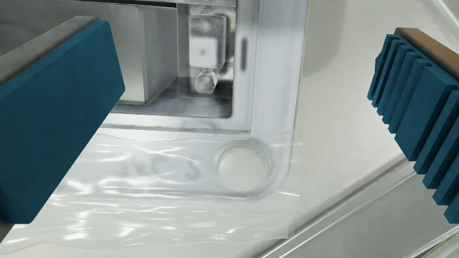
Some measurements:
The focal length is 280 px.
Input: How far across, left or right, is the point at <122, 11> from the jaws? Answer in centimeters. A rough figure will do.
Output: Left by 5 cm
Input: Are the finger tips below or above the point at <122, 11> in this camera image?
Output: Below
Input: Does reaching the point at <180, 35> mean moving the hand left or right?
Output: Left
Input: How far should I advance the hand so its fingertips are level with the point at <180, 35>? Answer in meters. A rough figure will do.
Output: Approx. 0.06 m
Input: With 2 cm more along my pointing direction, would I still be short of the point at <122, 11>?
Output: Yes
